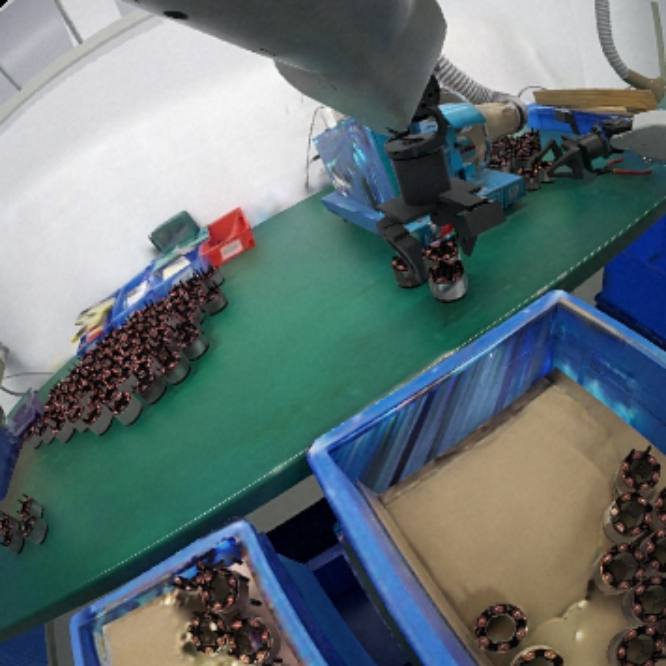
> Where along the depth axis is the stator located at 451,285, counting from the camera in cm? Just the number.
41.8
> Which has the larger depth value, the point at 511,562 or the dark green small box located at 161,234?
dark green small box located at 161,234
> I'd like the distance from the camera to the wound stators located at 232,637. In cm, please. Just the number.
23.5
> So is the blue bin located at 322,655 further from the camera than 38cm, would you say? Write 1 for yes and 0 for no.
0
> How much farther away does the red parts tray located at 219,249 sit than the point at 532,547 in cm? Just the number.
57.3
> what is distance of the point at 275,313 to the camera
In cm, please. Just the number.
58.2
